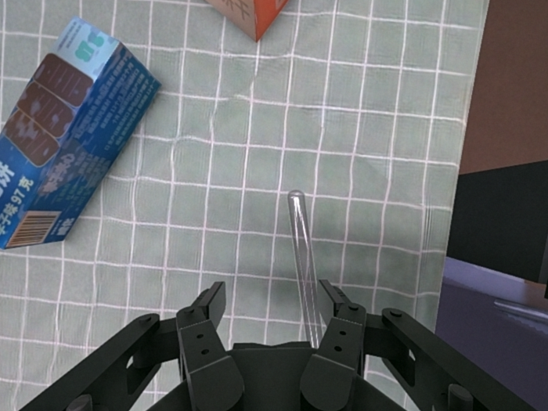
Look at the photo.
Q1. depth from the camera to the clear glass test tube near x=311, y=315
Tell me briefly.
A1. Approximately 18.7 cm.

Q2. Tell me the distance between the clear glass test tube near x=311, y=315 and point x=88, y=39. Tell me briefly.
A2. Roughly 30.7 cm.

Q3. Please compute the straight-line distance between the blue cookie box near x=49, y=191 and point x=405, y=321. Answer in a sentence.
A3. It comes to 27.8 cm.

